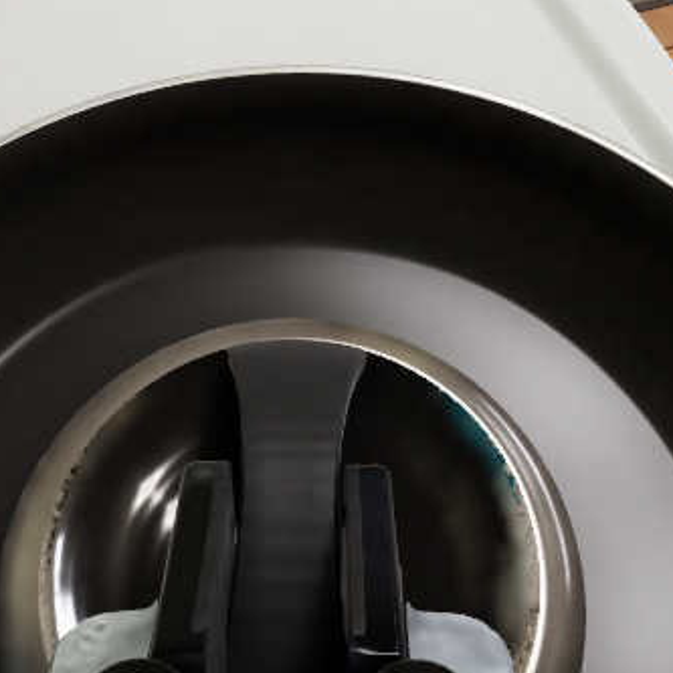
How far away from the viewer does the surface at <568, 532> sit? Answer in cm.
17.0 cm.

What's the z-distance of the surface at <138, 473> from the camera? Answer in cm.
17.7 cm.

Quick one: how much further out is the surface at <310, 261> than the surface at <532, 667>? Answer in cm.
7.4 cm.

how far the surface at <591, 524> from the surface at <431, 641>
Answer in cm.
8.4 cm.

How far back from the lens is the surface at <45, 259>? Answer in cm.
21.6 cm.

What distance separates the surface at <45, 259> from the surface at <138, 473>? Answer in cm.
6.3 cm.

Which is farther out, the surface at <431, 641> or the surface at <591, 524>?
The surface at <591, 524>.

